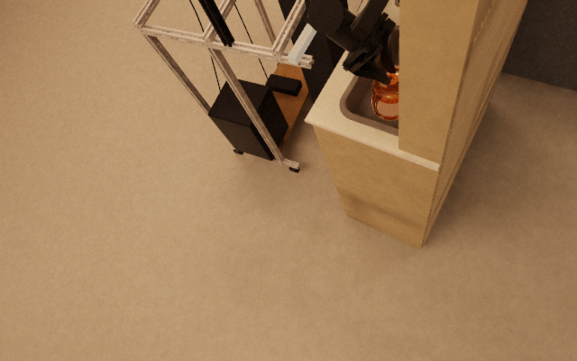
(1) Camera-to-spot at pixel 545,69 range?
Solution: Approximately 1.37 metres.
(2) Camera-to-spot at pixel 385,159 range?
Solution: Approximately 0.81 metres.
(3) Camera-to-spot at pixel 567,86 range?
Solution: Approximately 1.38 metres.
(4) Camera-to-spot at pixel 117,69 range?
Solution: Approximately 2.02 metres.
(5) Camera-to-spot at pixel 79,340 range?
Solution: Approximately 1.49 metres.
(6) Camera-to-spot at pixel 407,205 range?
Solution: Approximately 0.98 metres.
(7) For this image, is the spot at pixel 485,278 less than 0.65 metres away from the camera?
Solution: nope
